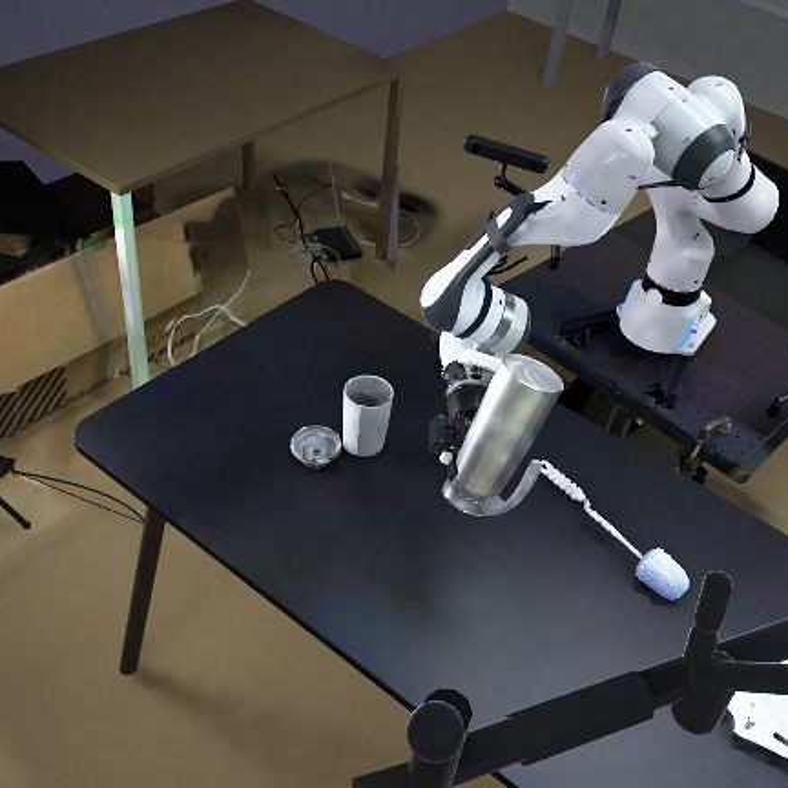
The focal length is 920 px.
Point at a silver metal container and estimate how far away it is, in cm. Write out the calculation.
Pixel: (529, 383)
Edges: (473, 515), (544, 365)
Span in the image = sqrt((544 - 473)^2 + (515 - 365)^2) = 166 px
True span ≈ 24.5 cm
Distance from the camera = focal length * true span / span in the image = 920 * 24.5 / 166 = 135.8 cm
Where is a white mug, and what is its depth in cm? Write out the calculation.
Pixel: (365, 391)
Edges: (368, 375), (368, 455)
Span in the image = 455 - 375 = 80 px
True span ≈ 14.0 cm
Distance from the camera = focal length * true span / span in the image = 920 * 14.0 / 80 = 161.0 cm
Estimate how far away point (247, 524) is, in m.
1.475
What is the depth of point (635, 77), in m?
1.335
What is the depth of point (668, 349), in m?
1.821
